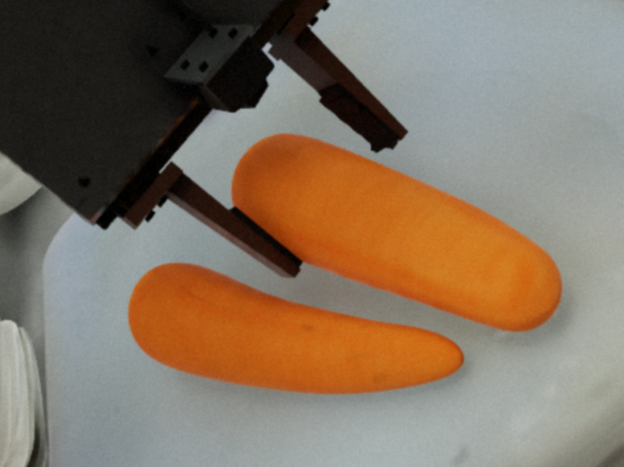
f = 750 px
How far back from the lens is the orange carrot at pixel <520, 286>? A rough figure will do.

23 cm

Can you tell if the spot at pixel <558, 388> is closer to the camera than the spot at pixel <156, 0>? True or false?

True

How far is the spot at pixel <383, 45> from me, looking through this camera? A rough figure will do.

43 cm

